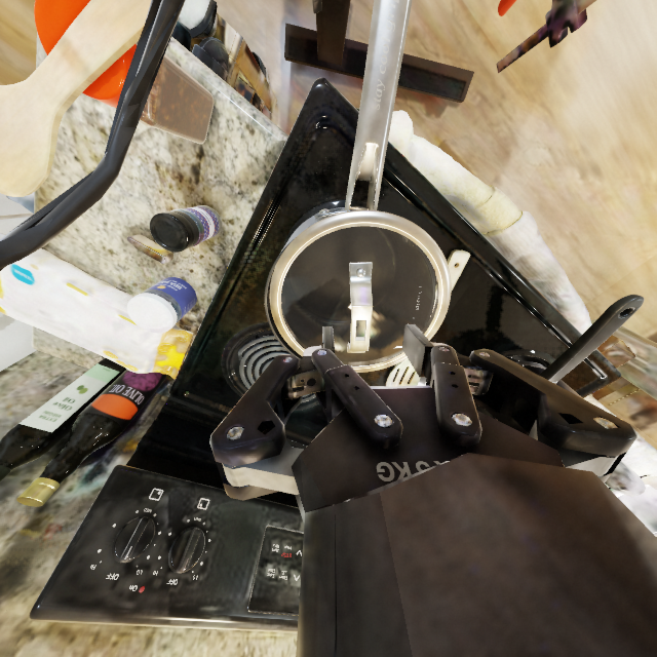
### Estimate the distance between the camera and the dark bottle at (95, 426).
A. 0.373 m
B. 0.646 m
A.

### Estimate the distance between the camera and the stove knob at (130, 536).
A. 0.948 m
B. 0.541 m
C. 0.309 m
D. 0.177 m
C.

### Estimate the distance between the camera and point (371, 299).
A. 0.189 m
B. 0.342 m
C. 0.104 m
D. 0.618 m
A.

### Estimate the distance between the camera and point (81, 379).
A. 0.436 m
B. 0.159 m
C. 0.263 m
A.

